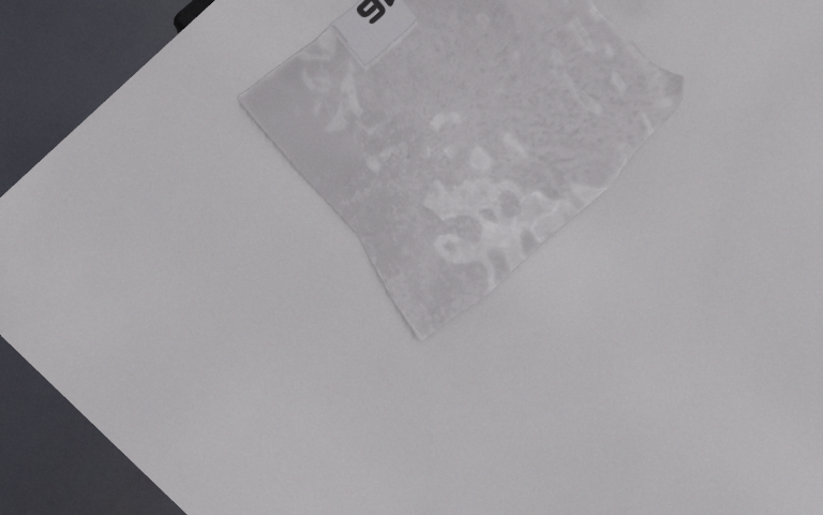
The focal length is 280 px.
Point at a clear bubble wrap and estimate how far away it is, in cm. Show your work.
Pixel: (446, 150)
Endpoints: (338, 214), (599, 9)
Size in pixels = √((599 - 338)² + (214 - 9)²) = 332 px
Real size ≈ 24.7 cm
Depth = focal length × real size / size in pixels = 280 × 24.7 / 332 = 20.8 cm
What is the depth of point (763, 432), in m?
0.196
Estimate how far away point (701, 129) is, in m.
0.207
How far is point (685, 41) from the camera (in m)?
0.211
